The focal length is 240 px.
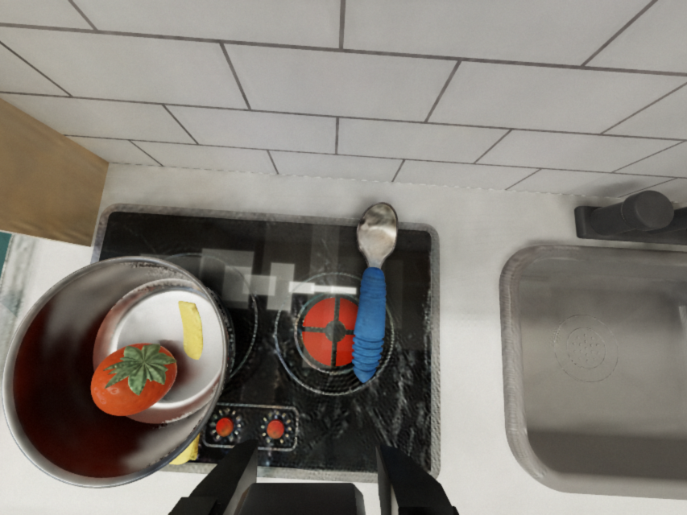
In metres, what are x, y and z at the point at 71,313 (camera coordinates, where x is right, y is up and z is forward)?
(-0.171, -0.035, 0.142)

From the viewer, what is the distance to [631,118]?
0.421 feet

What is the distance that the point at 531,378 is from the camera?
0.244 meters

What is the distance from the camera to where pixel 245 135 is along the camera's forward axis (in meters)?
0.153

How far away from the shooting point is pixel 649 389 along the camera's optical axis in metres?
0.250

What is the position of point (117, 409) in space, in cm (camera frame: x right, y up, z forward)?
(-12.5, -8.4, 12.7)

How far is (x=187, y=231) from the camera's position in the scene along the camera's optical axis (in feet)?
0.615

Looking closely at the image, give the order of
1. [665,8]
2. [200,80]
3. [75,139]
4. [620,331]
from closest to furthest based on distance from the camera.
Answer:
1. [665,8]
2. [200,80]
3. [75,139]
4. [620,331]

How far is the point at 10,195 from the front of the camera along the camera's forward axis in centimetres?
13.5

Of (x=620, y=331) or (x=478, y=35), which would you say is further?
(x=620, y=331)

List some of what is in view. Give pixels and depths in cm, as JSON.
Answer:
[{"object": "red strawberry", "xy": [136, 380], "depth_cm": 13.2}, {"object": "blue handled spoon", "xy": [373, 309], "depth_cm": 17.2}]

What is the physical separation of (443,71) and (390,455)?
0.165 metres

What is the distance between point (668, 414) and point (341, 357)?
33.4 centimetres

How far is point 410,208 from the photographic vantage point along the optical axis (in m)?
0.206

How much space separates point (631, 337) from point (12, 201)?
20.39 inches

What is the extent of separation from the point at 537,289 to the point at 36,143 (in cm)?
42.7

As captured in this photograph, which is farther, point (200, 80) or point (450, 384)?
point (450, 384)

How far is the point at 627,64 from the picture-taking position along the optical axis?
10.0cm
